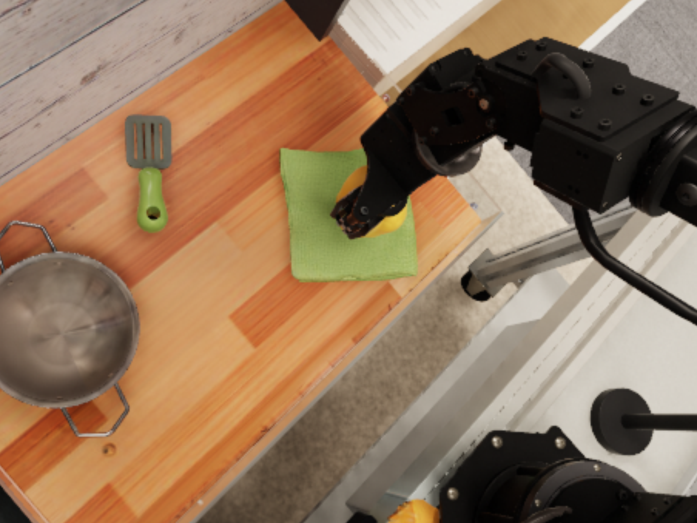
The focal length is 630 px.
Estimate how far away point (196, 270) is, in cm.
46.4
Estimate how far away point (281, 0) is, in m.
0.525
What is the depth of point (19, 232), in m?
0.437
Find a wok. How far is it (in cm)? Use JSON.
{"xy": [87, 326], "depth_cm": 43.6}
